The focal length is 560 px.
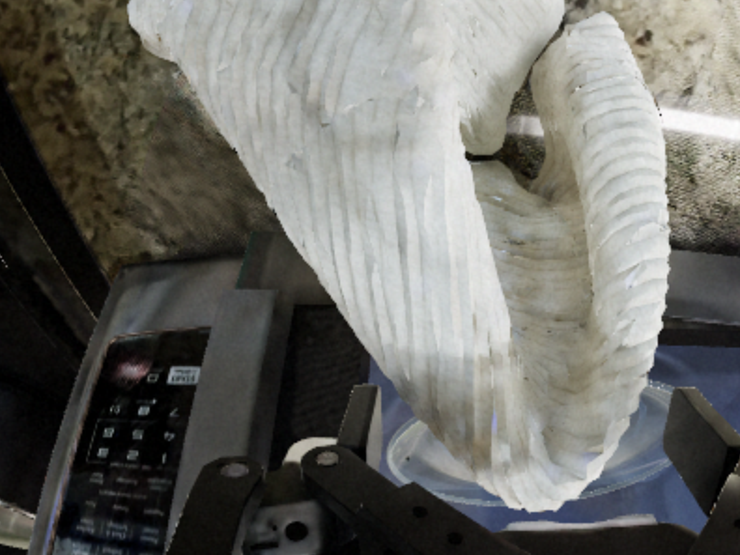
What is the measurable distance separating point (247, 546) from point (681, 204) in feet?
1.005

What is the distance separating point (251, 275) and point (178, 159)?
3.36 inches

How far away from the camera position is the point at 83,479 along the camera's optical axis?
24.2cm

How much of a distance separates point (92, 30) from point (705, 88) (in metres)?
0.309

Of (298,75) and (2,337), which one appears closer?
(298,75)

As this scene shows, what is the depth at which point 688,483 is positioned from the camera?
125mm

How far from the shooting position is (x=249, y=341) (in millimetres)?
212

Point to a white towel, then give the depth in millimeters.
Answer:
[350, 71], 142 millimeters

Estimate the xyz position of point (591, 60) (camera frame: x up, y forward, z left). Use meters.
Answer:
(0.085, 0.192, -0.083)

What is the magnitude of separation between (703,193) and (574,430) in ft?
0.702

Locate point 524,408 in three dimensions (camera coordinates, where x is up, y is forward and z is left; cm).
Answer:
(-3.9, 16.0, -4.7)

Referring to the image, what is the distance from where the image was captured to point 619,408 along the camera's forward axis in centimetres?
15.0

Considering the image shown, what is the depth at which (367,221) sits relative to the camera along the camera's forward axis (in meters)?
0.146

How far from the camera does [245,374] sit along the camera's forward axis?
0.663ft

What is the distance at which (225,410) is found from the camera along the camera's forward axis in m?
0.193

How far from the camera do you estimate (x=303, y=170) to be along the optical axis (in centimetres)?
15.6

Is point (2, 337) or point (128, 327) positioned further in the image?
point (2, 337)

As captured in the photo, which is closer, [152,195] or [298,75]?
[298,75]
